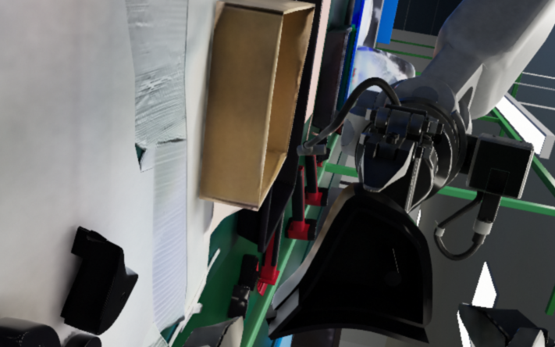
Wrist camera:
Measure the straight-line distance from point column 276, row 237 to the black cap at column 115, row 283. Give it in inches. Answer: That's roughly 38.6 inches.
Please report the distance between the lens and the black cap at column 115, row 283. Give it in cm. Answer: 38.6 centimetres from the camera.
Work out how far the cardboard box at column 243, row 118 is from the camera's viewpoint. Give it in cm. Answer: Maybe 62.5 centimetres.
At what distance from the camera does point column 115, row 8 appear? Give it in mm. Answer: Depth: 391 millimetres.
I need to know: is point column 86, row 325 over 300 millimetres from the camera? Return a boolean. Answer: True
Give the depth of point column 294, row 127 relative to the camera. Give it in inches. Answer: Somewhere near 45.0 inches.
